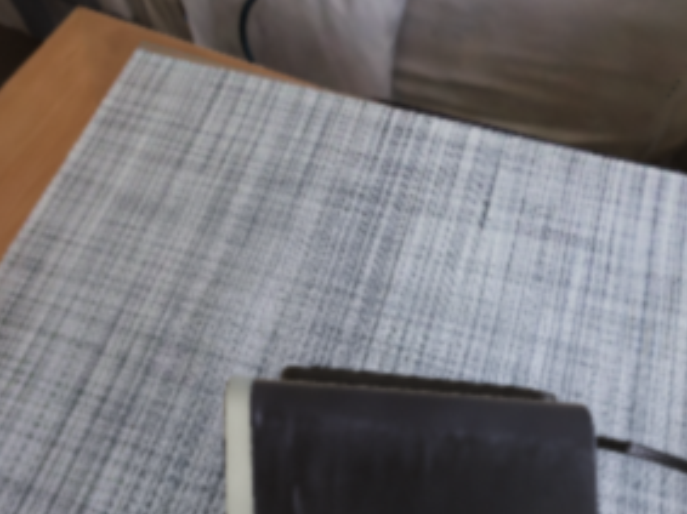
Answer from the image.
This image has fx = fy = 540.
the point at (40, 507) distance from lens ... 216 millimeters
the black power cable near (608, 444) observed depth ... 169 millimeters
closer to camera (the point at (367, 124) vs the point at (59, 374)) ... the point at (59, 374)
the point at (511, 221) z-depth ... 244 millimeters
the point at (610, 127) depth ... 498 millimeters
